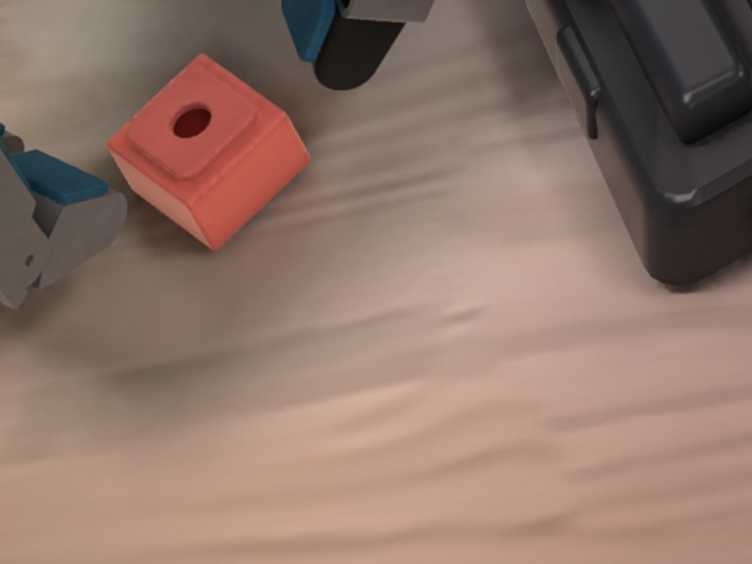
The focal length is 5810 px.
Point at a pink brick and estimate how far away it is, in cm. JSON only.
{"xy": [219, 148], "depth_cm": 133.2}
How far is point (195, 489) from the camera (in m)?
1.304
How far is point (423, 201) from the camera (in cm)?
133.2
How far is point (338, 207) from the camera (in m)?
1.339
